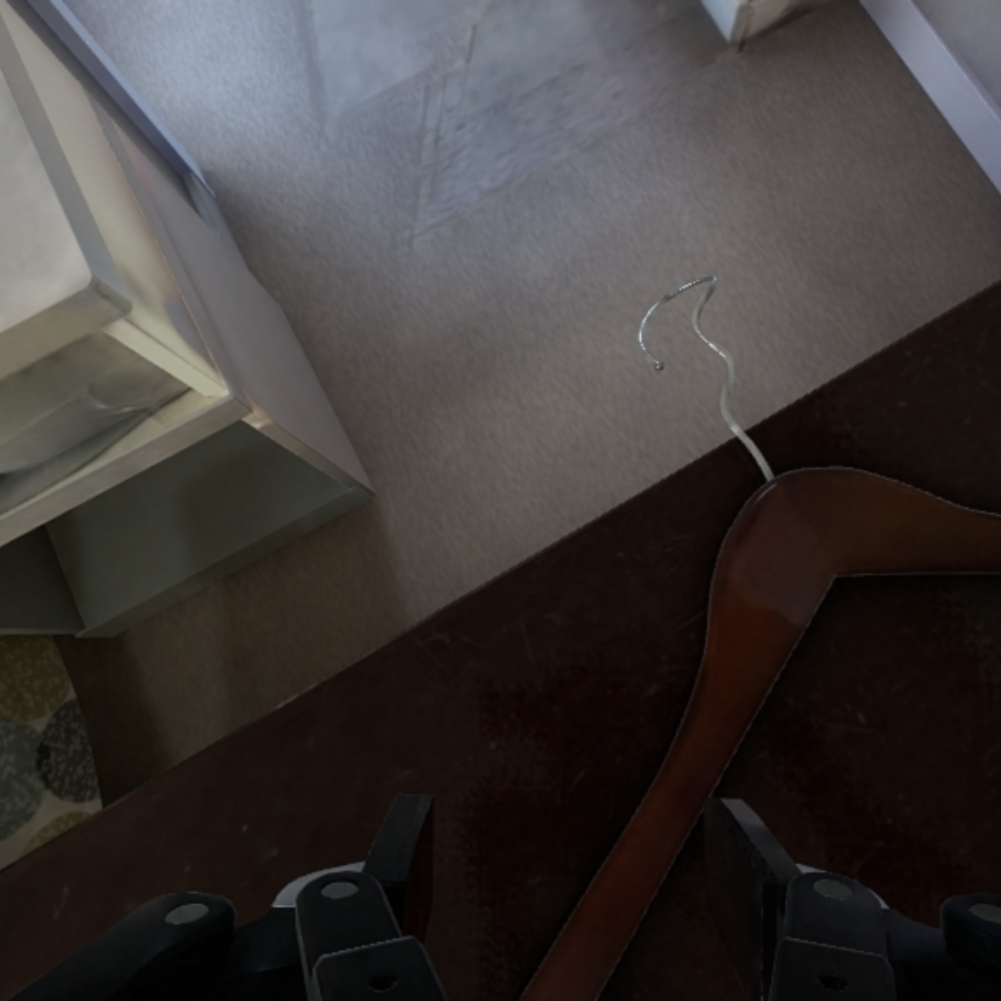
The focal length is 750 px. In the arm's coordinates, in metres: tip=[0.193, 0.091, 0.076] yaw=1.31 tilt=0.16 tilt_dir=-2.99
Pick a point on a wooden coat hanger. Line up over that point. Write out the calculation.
Wooden coat hanger: at (784, 572)
Going straight down, the gripper lands at: (572, 742)
Error right in the image ≈ 0.081 m
Error up in the image ≈ 0.063 m
Image right, in the arm's axes = (cos(yaw), sin(yaw)) = (cos(1.31), sin(1.31)) = (0.258, 0.966)
Image up, in the arm's axes = (-sin(yaw), cos(yaw)) = (-0.966, 0.258)
Move = error right * image right + error up * image up = 0.081 * (0.258, 0.966) + 0.063 * (-0.966, 0.258) = (-0.040, 0.095) m
New position = tip + move = (0.193, 0.091) + (-0.040, 0.095) = (0.153, 0.186) m
Length of the move = sqrt((-0.040)^2 + 0.095^2) = 0.103 m
Lined up to begin with (within 0.02 m)? 0.103 >= 0.02, so no
